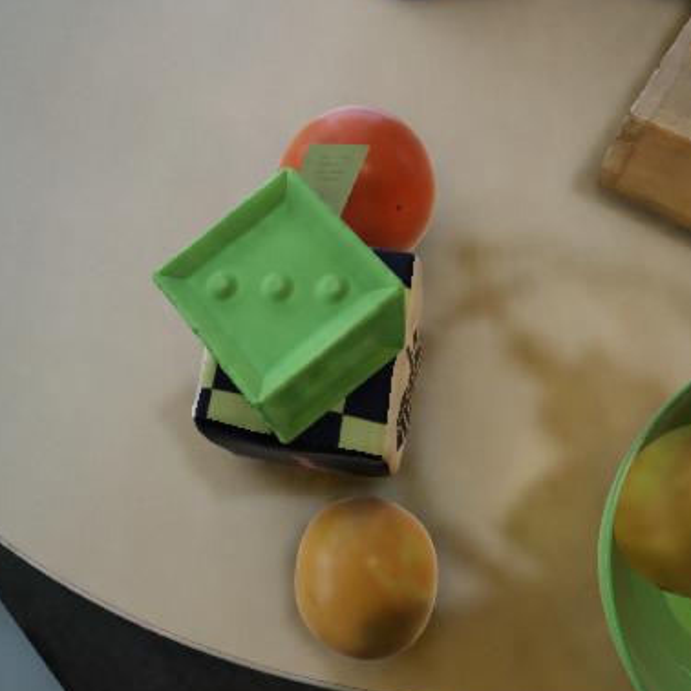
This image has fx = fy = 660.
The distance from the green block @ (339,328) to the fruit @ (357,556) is 0.096 meters.
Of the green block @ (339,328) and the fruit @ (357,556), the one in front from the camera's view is the green block.
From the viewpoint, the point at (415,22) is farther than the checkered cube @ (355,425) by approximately 0.146 meters.
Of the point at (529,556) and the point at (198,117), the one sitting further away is the point at (198,117).
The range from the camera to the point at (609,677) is 0.267 meters.
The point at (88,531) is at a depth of 0.304 meters.
